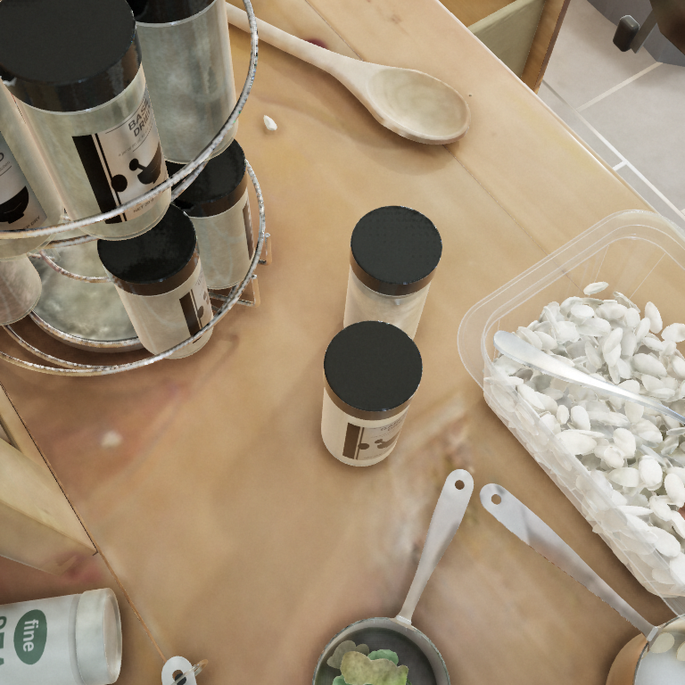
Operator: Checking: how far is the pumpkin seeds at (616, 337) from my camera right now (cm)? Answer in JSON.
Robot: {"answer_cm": 42.8}
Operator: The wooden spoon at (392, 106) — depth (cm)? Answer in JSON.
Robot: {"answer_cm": 52.6}
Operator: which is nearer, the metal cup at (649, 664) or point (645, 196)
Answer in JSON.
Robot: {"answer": "metal cup at (649, 664)"}
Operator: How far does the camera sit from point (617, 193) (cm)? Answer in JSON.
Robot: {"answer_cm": 51.5}
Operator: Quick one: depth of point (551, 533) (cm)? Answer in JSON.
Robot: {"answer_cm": 36.3}
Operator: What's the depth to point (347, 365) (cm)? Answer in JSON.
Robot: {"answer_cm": 35.6}
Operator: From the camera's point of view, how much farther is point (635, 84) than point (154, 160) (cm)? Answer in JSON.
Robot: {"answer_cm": 145.8}
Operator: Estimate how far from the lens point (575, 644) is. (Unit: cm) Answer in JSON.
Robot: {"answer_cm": 39.6}
